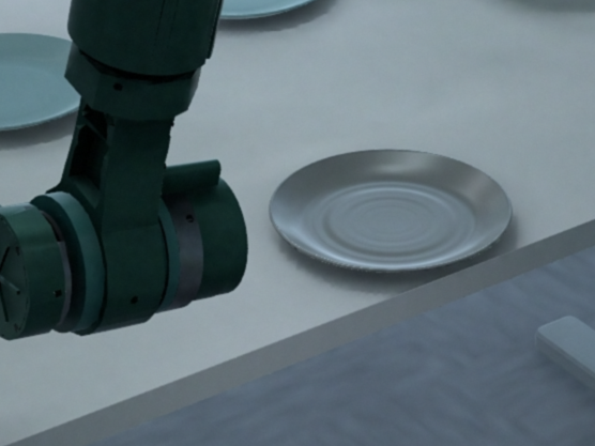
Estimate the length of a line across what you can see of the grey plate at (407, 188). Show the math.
Actual size ≈ 18.3 cm
Edges: (268, 210), (512, 210)
Apparent size = 512 - 268 = 244 px
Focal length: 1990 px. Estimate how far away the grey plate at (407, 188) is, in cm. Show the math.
Distance = focal length * actual size / apparent size = 1990 * 18.3 / 244 = 149.2 cm
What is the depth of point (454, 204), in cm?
152.4
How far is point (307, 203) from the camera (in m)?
1.523
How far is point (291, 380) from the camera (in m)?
2.646
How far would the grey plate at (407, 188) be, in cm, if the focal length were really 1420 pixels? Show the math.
Distance = focal length * actual size / apparent size = 1420 * 18.3 / 244 = 106.5 cm
